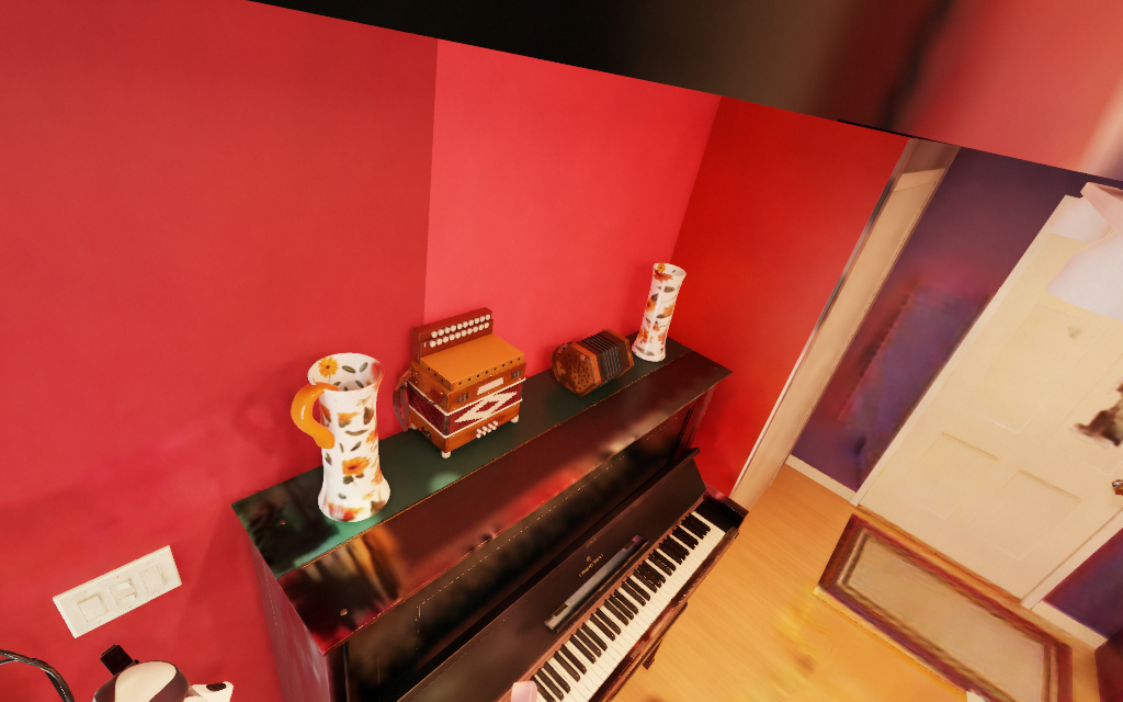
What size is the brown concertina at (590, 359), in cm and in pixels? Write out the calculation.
Real size ≈ 26.3 cm
Edge pixels: (556, 378), (628, 340)
Size in pixels = √((628 − 556)² + (378 − 340)²) = 81 px
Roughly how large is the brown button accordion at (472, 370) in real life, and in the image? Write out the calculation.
Real size ≈ 34.9 cm
Edge pixels: (394, 411), (516, 348)
Size in pixels = √((516 − 394)² + (411 − 348)²) = 137 px
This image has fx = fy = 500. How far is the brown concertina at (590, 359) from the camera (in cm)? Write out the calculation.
Distance = focal length × real size / size in pixels = 500 × 26.3 / 81 = 162.3 cm
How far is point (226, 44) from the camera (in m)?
0.701
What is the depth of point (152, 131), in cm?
68.6
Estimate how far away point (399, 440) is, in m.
1.258
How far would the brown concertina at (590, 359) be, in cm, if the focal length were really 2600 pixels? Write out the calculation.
Distance = focal length × real size / size in pixels = 2600 × 26.3 / 81 = 844.2 cm
